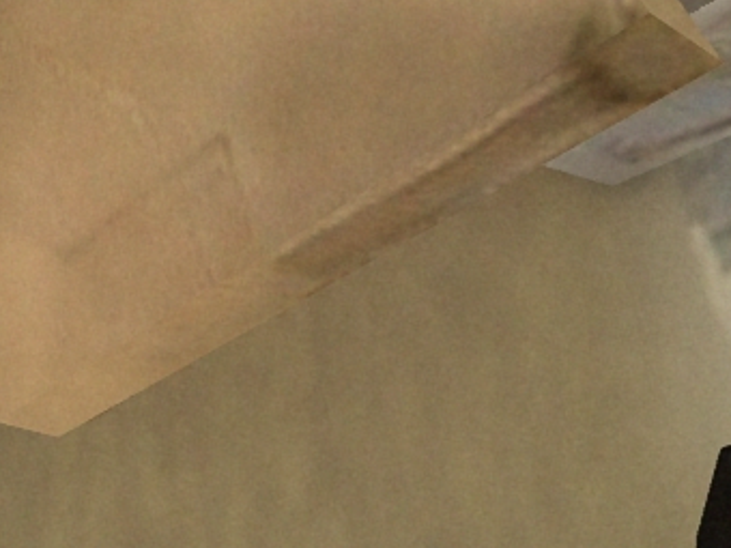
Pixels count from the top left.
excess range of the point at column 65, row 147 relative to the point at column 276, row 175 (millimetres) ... 62
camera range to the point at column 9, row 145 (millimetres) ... 349
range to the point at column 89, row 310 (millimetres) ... 315
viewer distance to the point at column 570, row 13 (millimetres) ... 215
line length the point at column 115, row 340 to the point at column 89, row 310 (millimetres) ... 15
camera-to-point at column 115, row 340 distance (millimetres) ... 306
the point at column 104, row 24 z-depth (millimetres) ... 316
